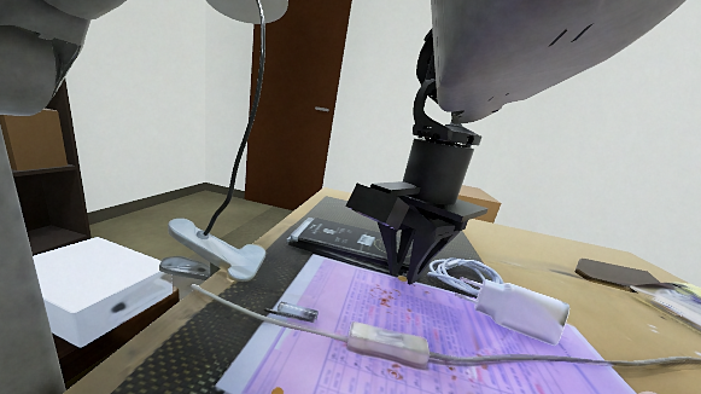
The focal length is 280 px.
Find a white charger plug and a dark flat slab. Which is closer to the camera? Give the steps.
White charger plug: at (506, 306), depth ≈ 27.7 cm
Dark flat slab: at (632, 277), depth ≈ 46.8 cm
Compare the depths: 27.7 < 46.8
Closer: white charger plug
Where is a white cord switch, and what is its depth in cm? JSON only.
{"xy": [410, 343], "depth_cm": 21.9}
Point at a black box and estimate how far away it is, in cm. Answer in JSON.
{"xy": [360, 239], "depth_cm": 39.7}
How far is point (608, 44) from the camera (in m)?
0.133
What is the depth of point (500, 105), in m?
0.218
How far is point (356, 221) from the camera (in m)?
0.530
